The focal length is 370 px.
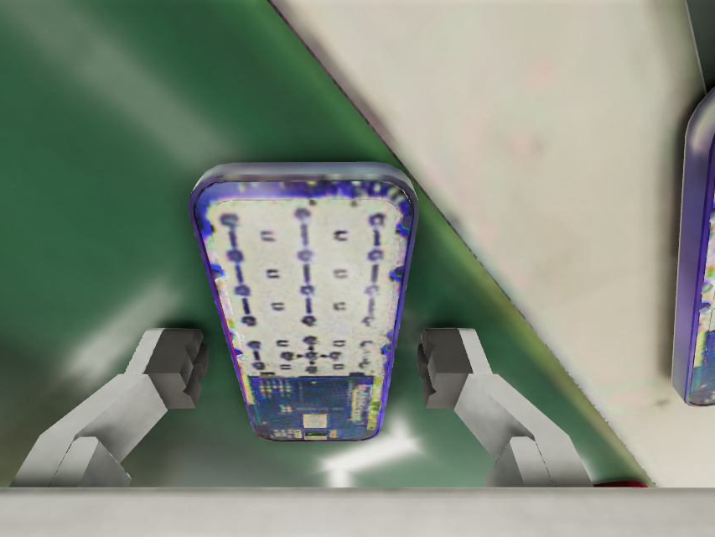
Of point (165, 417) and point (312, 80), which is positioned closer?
point (312, 80)

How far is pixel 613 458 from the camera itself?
191 millimetres

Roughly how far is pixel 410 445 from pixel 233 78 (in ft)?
0.54

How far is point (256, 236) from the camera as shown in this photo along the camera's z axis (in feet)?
0.27

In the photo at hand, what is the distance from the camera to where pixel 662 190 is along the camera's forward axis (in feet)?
0.28

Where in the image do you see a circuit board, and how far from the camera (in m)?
(329, 234), 0.082 m

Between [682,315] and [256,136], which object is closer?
[256,136]

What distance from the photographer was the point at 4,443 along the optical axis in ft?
0.51

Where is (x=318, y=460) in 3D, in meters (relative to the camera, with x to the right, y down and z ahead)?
(-0.019, 0.093, 0.180)

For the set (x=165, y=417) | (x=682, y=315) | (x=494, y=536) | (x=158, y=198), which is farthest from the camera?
(x=165, y=417)

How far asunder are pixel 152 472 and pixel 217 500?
0.15 metres

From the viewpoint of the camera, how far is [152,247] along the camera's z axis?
93 mm

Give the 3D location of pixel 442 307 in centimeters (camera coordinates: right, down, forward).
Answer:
(2.5, 1.2, 11.3)

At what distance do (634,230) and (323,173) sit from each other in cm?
7.6

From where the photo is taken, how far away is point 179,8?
6.1cm

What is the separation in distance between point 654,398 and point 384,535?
134mm

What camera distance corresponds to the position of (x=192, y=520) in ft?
0.20

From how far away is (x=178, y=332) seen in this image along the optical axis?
4.07 inches
